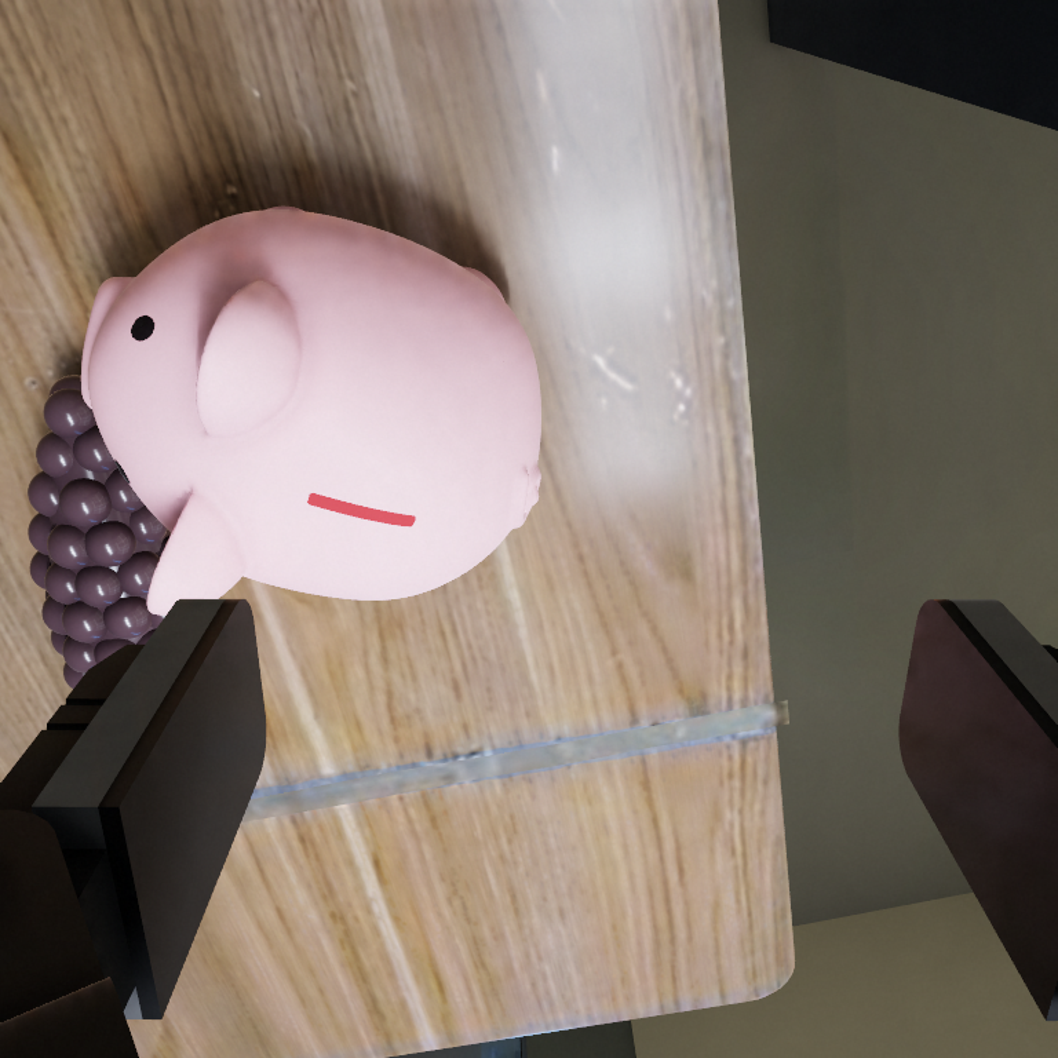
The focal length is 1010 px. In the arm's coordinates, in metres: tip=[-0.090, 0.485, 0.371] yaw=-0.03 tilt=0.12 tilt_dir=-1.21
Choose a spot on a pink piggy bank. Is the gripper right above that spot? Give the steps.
Pink piggy bank: at (219, 364)
Where the gripper would land: (509, 181)
Error right in the picture: about -0.077 m
Error up in the picture: about -0.017 m
Picture right, in the arm's axes = (cos(yaw), sin(yaw)) = (cos(-0.03), sin(-0.03)) = (1.000, -0.030)
Picture up, in the arm's axes = (-sin(yaw), cos(yaw)) = (0.030, 1.000)
Move = error right * picture right + error up * picture up = -0.077 * (1.000, -0.030) + (-0.017) * (0.030, 1.000) = (-0.078, -0.015) m
New position = tip + move = (-0.090, 0.485) + (-0.078, -0.015) = (-0.168, 0.470) m
Distance to move = sqrt((-0.078)^2 + (-0.015)^2) = 0.079 m
Lined up (within 0.02 m)? 0.079 >= 0.02, so no
